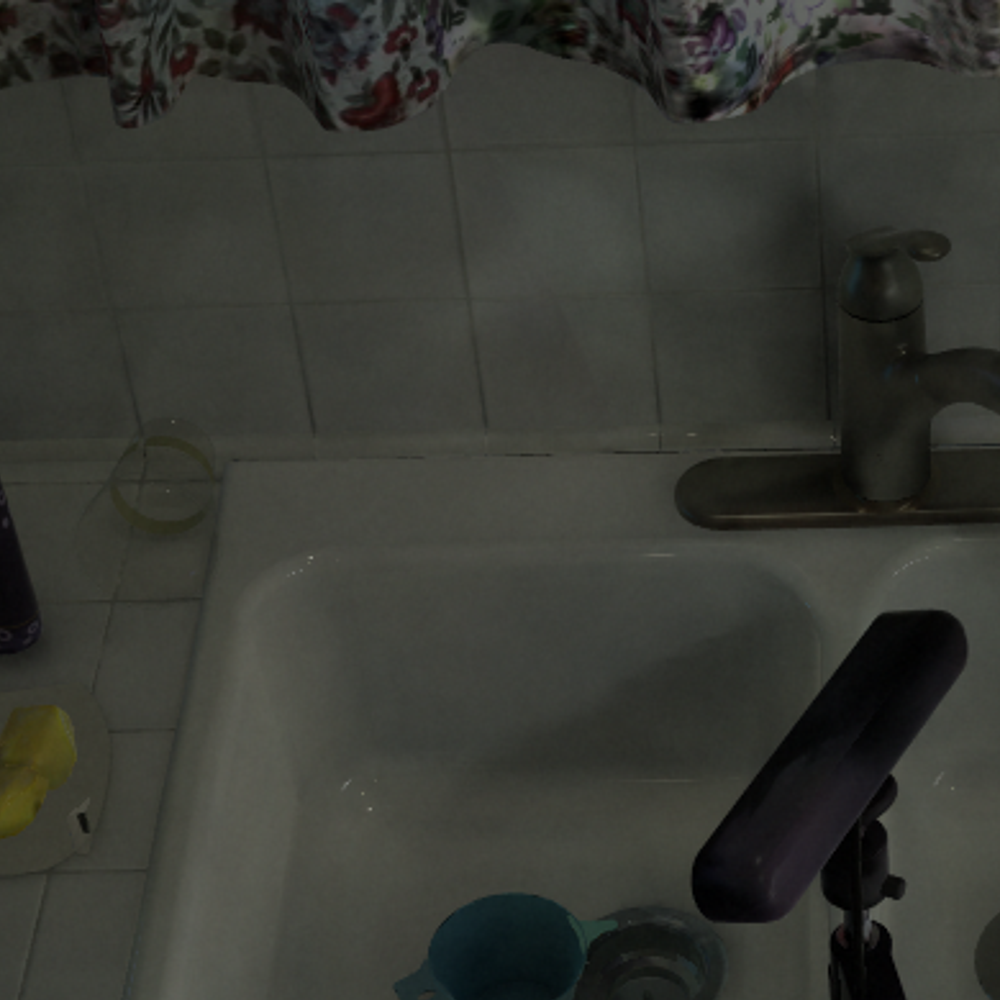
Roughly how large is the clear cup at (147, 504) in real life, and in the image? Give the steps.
Real size ≈ 12.1 cm
Edges: (147, 423), (147, 609)
Size in the image = 609 - 423 = 186 px
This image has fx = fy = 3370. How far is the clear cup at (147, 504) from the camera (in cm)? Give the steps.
Distance = focal length · real size / size in the image = 3370 · 12.1 / 186 = 219.2 cm
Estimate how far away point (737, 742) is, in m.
2.17
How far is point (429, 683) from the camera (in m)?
2.15
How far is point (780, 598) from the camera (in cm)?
208.0
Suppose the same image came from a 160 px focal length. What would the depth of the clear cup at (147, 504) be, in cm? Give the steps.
Distance = focal length · real size / size in the image = 160 · 12.1 / 186 = 10.4 cm
